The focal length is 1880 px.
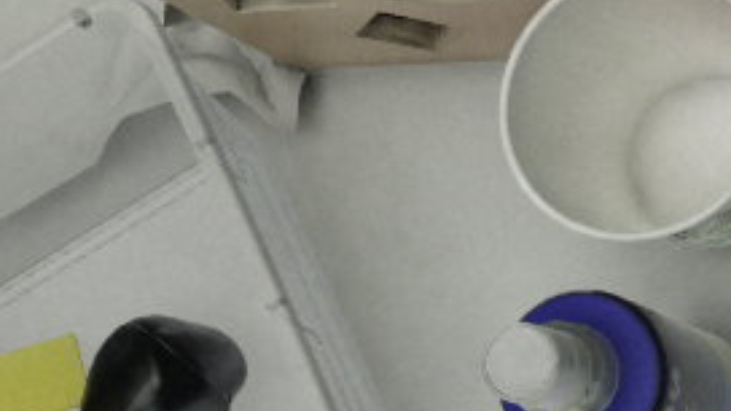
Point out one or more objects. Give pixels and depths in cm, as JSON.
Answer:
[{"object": "spray bottle", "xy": [651, 409], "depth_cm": 53.6}, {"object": "paper cup", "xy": [606, 89], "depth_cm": 65.0}]

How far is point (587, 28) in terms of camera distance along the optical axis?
2.012 ft

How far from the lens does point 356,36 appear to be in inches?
27.20

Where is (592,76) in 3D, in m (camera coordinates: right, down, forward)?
(0.077, -0.044, 0.638)

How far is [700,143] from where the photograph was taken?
26.54 inches

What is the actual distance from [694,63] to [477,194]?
4.01 inches

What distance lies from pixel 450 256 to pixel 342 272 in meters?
0.04

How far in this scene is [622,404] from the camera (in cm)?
53.4

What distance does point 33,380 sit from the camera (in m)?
0.76

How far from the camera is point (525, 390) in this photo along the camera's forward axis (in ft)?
1.62

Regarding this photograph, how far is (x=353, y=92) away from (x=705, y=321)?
0.549 feet

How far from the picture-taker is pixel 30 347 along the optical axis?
0.77m

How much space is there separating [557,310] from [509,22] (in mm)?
146

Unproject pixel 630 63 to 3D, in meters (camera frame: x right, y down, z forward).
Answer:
(0.092, -0.049, 0.648)

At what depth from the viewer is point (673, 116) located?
680 millimetres
